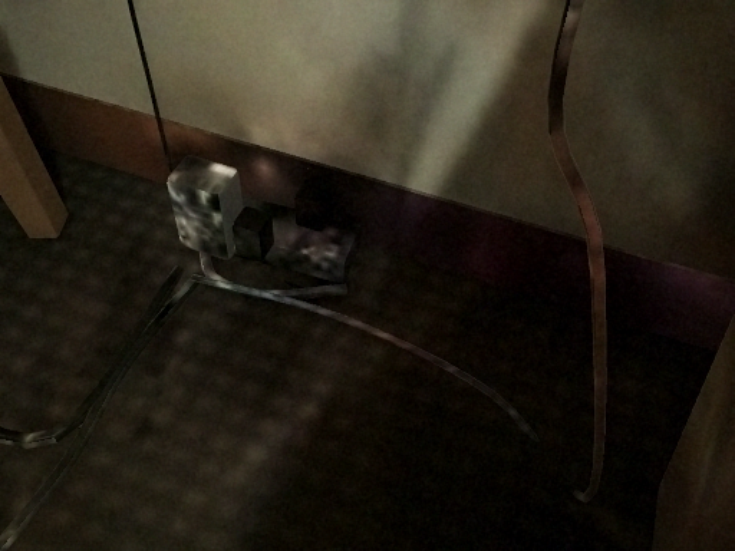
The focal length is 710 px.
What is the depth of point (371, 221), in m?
0.667
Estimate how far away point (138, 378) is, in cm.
58.6
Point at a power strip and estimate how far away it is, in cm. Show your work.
Location: (303, 244)
Edge pixels: (173, 211), (358, 249)
Size in the image = √((358 − 173)² + (249 − 211)²) = 189 px
Actual size ≈ 17.0 cm
Depth = focal length × actual size ÷ size in the image = 710 × 17.0 ÷ 189 = 63.9 cm
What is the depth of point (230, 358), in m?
0.602
